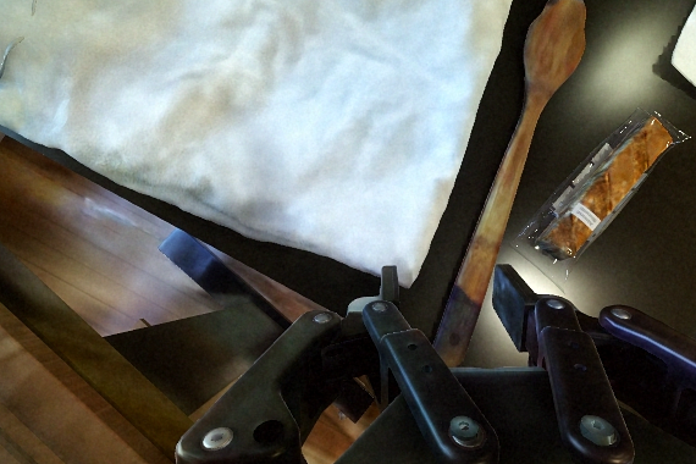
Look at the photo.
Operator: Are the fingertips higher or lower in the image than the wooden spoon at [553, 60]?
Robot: lower
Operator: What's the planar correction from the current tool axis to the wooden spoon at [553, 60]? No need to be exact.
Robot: right: 10 centimeters and up: 11 centimeters
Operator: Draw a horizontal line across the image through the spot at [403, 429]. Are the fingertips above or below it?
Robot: above
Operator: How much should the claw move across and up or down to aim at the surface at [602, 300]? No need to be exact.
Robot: right: 13 centimeters and down: 6 centimeters
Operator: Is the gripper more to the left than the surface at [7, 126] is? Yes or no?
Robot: no
